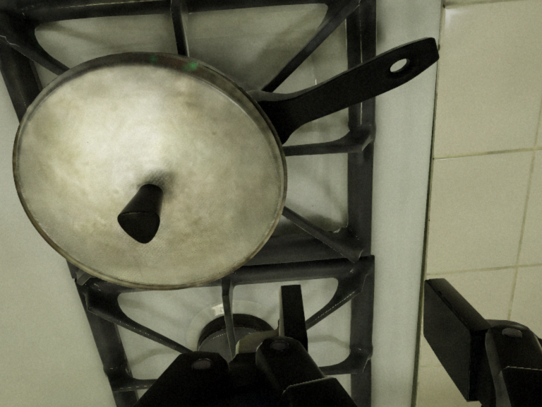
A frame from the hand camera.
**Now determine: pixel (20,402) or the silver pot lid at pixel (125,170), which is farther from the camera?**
Pixel (20,402).

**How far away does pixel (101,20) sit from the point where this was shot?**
344 millimeters.

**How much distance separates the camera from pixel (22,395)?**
513 millimeters.

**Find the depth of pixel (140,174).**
284 millimeters.

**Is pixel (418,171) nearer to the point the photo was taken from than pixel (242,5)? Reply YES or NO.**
NO.

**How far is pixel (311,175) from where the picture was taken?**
430 millimeters.

